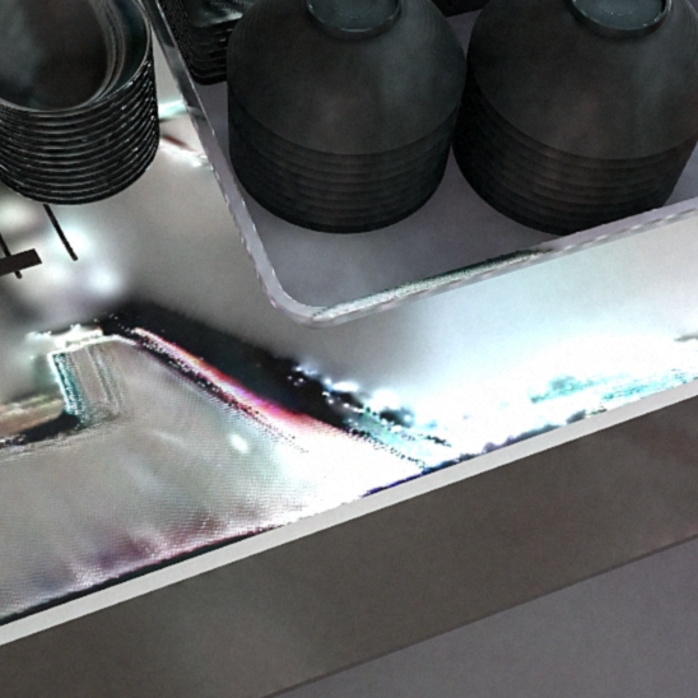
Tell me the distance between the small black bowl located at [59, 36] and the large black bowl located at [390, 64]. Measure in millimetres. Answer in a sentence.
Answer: A straight line from the small black bowl located at [59, 36] to the large black bowl located at [390, 64] would be 245 mm long.
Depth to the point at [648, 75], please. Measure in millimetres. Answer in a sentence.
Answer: Looking through the camera, the point at [648, 75] is about 831 mm away.
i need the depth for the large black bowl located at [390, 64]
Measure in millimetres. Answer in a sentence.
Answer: The large black bowl located at [390, 64] sits 820 mm from the camera.
